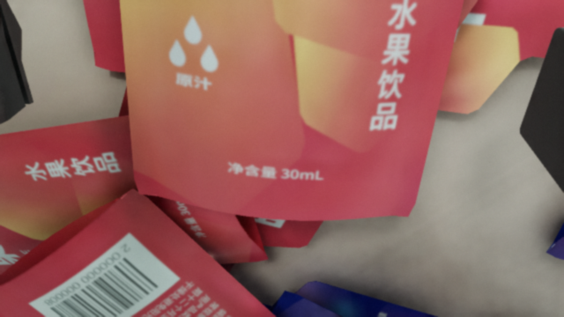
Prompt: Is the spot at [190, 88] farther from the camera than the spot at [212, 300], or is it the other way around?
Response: the spot at [212, 300]

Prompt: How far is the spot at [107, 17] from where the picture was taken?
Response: 12.6 cm

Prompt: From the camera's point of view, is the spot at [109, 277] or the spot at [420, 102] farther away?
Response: the spot at [109, 277]

